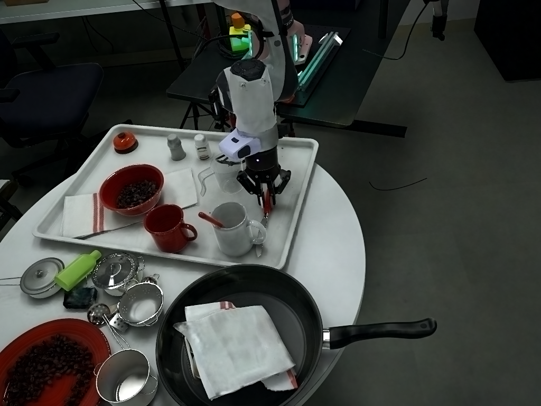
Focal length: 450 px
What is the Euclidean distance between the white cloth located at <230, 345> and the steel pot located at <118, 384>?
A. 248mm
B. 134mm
A. 248mm
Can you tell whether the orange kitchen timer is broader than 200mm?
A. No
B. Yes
A. No
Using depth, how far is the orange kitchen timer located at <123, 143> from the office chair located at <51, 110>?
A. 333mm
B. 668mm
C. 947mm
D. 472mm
C. 947mm
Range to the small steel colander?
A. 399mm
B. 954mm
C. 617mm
B. 954mm
